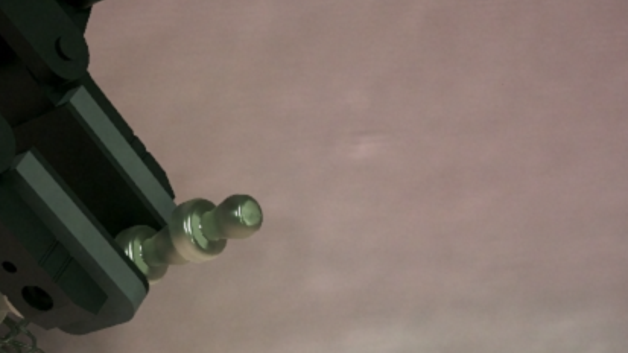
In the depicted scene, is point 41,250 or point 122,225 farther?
point 122,225

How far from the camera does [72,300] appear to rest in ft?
0.941

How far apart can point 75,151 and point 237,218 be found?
0.124 feet

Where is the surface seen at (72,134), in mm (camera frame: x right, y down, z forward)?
(-45, -8, 296)

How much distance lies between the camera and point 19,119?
30.2cm

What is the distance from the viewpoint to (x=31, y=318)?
0.295 metres

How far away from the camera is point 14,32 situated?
28.8cm

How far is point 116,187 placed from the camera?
0.301 m

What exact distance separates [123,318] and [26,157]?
37 millimetres

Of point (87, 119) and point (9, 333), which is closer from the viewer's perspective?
point (87, 119)

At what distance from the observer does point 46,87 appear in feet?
0.969

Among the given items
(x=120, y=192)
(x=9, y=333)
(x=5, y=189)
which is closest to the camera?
(x=5, y=189)

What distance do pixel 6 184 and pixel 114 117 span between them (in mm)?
32

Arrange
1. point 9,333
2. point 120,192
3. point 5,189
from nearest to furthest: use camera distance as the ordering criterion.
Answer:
point 5,189, point 120,192, point 9,333

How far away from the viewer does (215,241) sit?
0.290m

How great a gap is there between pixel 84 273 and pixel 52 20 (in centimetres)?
4.7

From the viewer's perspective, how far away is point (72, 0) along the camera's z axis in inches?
11.94

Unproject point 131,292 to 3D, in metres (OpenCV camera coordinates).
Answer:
(-0.034, 0.021, 0.293)

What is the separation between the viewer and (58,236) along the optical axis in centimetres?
28.7

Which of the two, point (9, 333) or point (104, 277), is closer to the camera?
point (104, 277)

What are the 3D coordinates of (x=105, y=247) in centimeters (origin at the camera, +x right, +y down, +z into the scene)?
(-3.8, 1.3, 29.1)

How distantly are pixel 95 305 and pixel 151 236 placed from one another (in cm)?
1.9

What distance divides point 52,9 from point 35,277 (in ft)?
0.164
